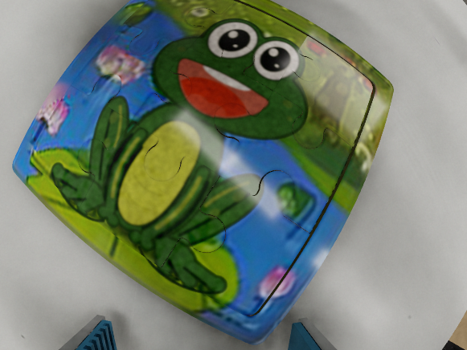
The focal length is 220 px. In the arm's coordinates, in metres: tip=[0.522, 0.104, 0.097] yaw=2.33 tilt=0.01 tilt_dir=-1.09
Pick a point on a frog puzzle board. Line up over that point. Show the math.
Frog puzzle board: pixel (347, 195)
Spot straight below the gripper: (201, 326)
Error right in the picture ≈ 0.061 m
Error up in the picture ≈ 0.057 m
Picture right, in the arm's axes = (cos(yaw), sin(yaw)) = (cos(2.33), sin(2.33)) = (-0.688, 0.725)
Picture up, in the arm's axes = (-sin(yaw), cos(yaw)) = (-0.725, -0.688)
Move = error right × picture right + error up × picture up = 0.061 × (-0.688, 0.725) + 0.057 × (-0.725, -0.688) = (-0.083, 0.005) m
Goal = tip + move = (0.522, 0.104) + (-0.083, 0.005) = (0.439, 0.109) m
Length of the move = √((-0.083)² + 0.005²) = 0.083 m
Lined up before the move (within 0.02 m)? 0.083 ≥ 0.02, so no
